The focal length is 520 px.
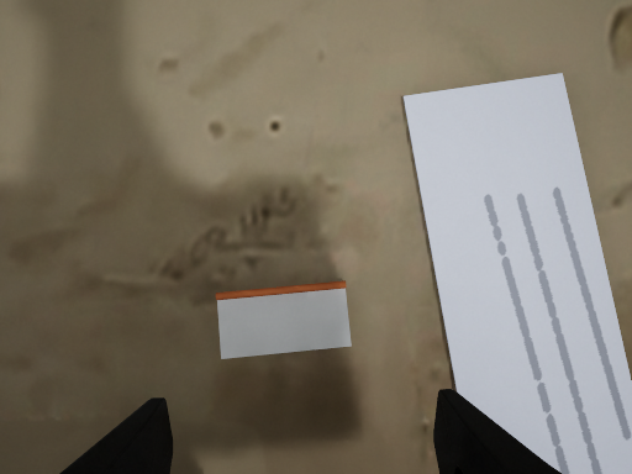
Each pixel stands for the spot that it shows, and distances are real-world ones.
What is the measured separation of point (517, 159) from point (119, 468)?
0.144 metres

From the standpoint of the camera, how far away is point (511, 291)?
161mm

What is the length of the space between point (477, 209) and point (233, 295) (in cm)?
8.2

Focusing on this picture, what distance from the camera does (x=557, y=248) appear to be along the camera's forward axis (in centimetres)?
16.4

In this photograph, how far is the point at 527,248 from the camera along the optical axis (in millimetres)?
164

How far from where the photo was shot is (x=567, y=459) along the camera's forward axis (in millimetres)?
155

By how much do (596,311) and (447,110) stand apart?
7.9 centimetres

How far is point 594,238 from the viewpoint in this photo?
165mm

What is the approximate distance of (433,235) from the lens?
0.163m

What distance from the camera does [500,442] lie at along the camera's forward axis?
8.1cm

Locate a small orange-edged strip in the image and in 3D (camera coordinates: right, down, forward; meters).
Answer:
(252, 335), at (-0.019, 0.030, 0.158)

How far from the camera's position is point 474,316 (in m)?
0.160

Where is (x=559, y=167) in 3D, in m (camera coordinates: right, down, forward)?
(0.079, -0.023, 0.168)

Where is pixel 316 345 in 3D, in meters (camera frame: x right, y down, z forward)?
(0.000, 0.033, 0.158)

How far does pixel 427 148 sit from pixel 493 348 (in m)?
0.066
